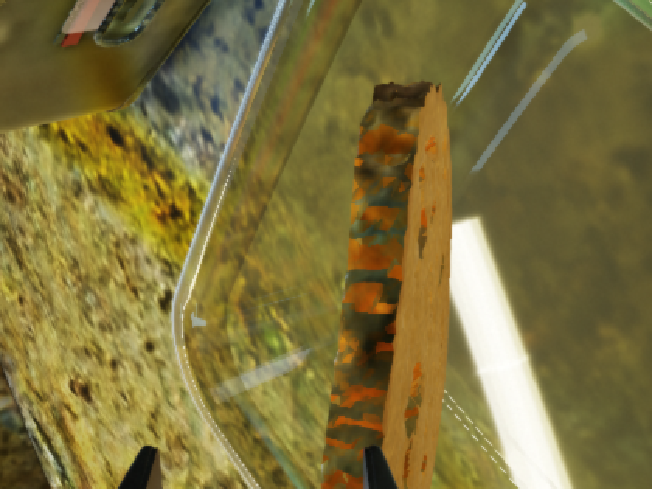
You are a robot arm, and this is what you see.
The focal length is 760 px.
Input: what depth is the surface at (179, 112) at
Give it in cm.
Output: 28.7
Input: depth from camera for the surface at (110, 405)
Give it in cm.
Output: 42.6
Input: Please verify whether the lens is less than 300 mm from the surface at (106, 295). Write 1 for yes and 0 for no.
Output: 0
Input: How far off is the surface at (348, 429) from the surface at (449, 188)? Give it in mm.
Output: 71
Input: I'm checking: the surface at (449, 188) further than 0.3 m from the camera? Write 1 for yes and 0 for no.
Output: 0
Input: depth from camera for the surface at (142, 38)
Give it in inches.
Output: 8.8
